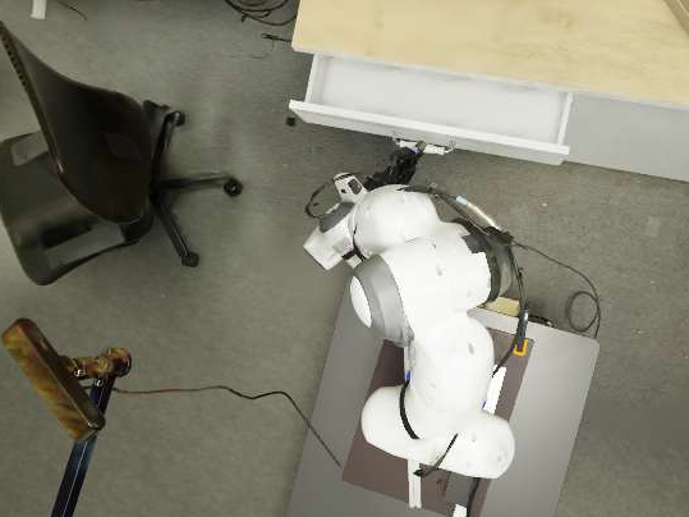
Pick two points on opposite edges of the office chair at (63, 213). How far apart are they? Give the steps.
Real size ~ 67.5 cm
Opposite edges: (30, 280), (123, 93)
Apparent size = sqrt((123 - 30)**2 + (280 - 93)**2) = 209 px
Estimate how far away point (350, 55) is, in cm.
119.3
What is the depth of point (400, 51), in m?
1.17
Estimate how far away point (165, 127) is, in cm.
213.0
